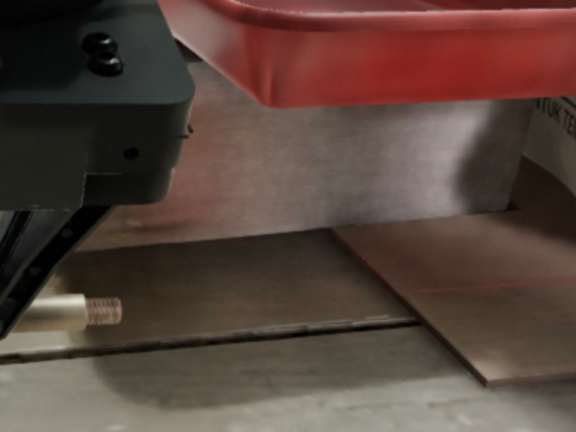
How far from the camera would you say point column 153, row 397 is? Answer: ~0.32 metres.
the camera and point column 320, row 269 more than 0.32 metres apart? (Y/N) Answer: Y.
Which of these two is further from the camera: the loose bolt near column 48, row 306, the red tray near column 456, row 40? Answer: The red tray.
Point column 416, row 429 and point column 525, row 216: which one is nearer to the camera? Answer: Point column 416, row 429.
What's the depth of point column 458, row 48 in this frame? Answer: ~0.35 metres.
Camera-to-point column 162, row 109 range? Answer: ~0.12 metres.
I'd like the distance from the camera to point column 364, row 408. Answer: ~0.34 metres.
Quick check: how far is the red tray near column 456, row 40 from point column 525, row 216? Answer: ~0.21 metres.
